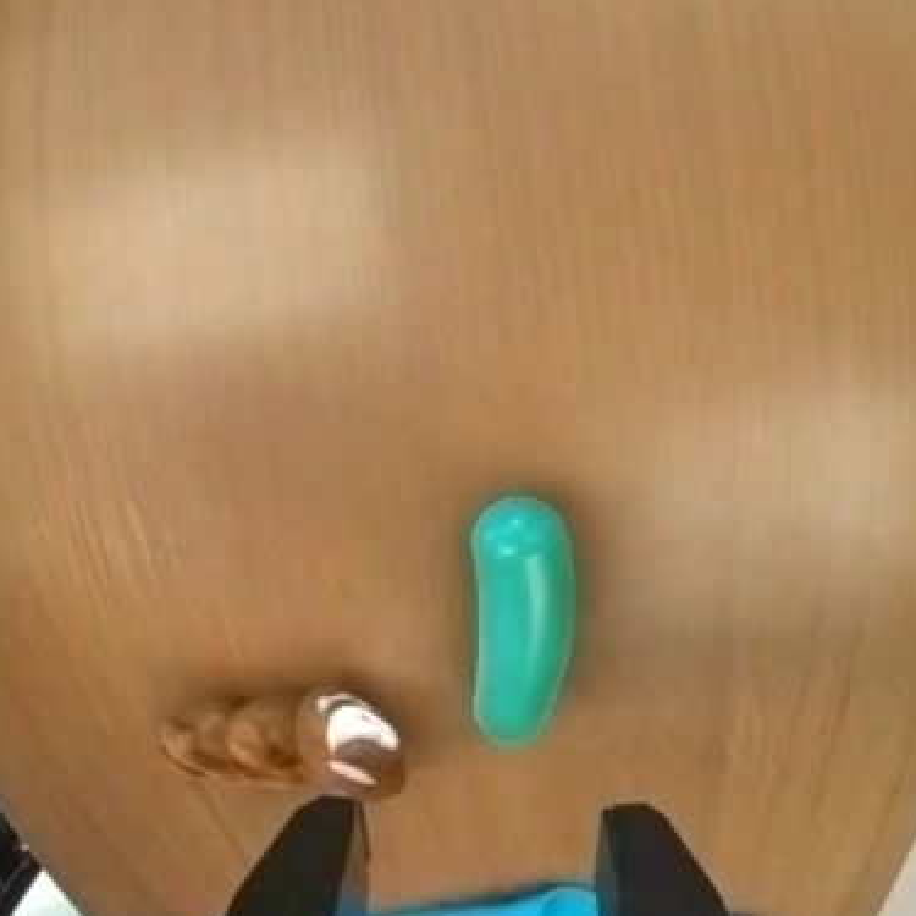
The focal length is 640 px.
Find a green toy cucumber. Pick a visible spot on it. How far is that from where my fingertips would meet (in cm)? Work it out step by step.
Where the fingertips would meet: at (482, 829), depth ~ 10.6 cm
Green toy cucumber: at (528, 621), depth ~ 13.9 cm
Forward = object depth - fingertip depth = 13.9 - 10.6 = 3.3 cm
Right of the fingertips ~ 1.0 cm
Down from the fingertips ~ -3.4 cm
Distance = sqrt(forward**2 + right**2 + down**2) = sqrt(3.3**2 + 1.0**2 + (-3.4)**2) = 4.8 cm
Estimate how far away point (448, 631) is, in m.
0.170
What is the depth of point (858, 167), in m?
0.142
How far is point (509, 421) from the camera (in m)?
0.157
